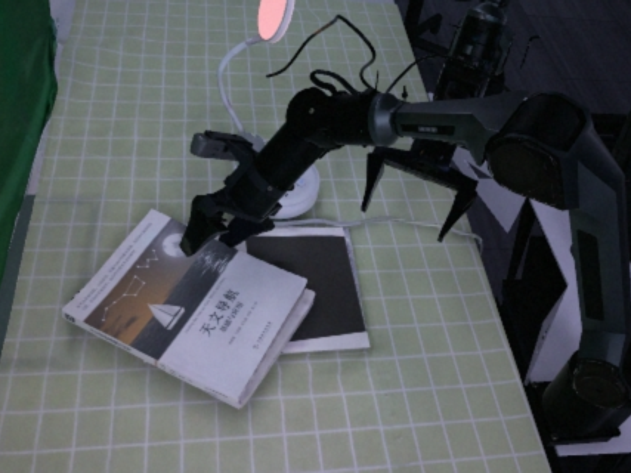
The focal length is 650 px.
The segment joining the white book at pixel (172, 321) and the white electrical appliance at pixel (280, 16) has a length of 0.384 m.
The segment joining the point at (105, 416) and the point at (374, 70) has a length of 0.831 m.
The segment joining the point at (479, 73) and the point at (415, 349) has a length of 0.384 m.
The segment joining the point at (31, 317) and the point at (410, 345) has a length of 0.485 m.
The camera is separated from the point at (105, 416) by 0.753 m.
The white book at pixel (172, 321) sits 0.796 m from the camera.
The image puts the white electrical appliance at pixel (280, 16) at a depth of 0.762 m.
The z-distance from the camera to the point at (415, 349) is 0.863 m.
